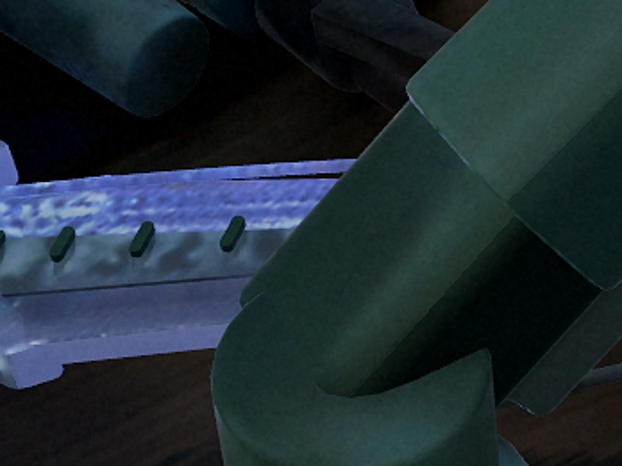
Is it the spot at pixel (227, 418) or the spot at pixel (197, 304) that's closer to the camera?
A) the spot at pixel (197, 304)
B) the spot at pixel (227, 418)
=> B
Is it the spot at pixel (426, 393) or the spot at pixel (127, 74) that's closer to the camera?
A) the spot at pixel (127, 74)
B) the spot at pixel (426, 393)
=> B
What depth would a depth sensor at the camera report for the spot at pixel (217, 77)?
A) 319.2 centimetres
B) 76.5 centimetres
C) 156.2 centimetres
=> B
depth from camera for the spot at pixel (97, 434)
A) 139.5 centimetres
B) 274.0 centimetres
C) 71.1 centimetres
=> C
Give me the range from the camera to the spot at pixel (18, 145).
A) 76.2 centimetres
B) 113.5 centimetres
=> A
If you measured straight from the spot at pixel (227, 418) to the spot at pixel (426, 393) with a ruler, what would you get?
A) 8.3 centimetres
B) 3.1 centimetres
C) 5.1 centimetres
=> B
Say how far the spot at pixel (217, 77) is from the spot at pixel (127, 74).
A) 3.0 centimetres
B) 4.7 centimetres
C) 7.4 centimetres
D) 1.9 centimetres
=> A
